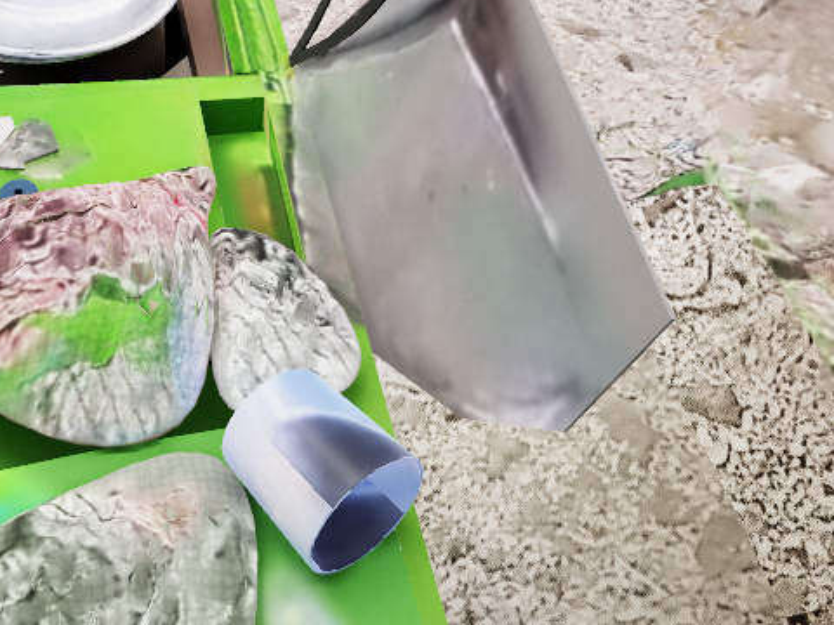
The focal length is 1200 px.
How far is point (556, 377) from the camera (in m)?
0.79
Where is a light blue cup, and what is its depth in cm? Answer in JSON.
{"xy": [320, 483], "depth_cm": 72.1}
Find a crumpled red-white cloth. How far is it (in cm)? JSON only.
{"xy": [56, 302], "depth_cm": 84.2}
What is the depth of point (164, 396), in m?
0.84
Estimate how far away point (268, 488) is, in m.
0.75
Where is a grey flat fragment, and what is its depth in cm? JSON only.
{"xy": [30, 141], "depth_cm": 104.1}
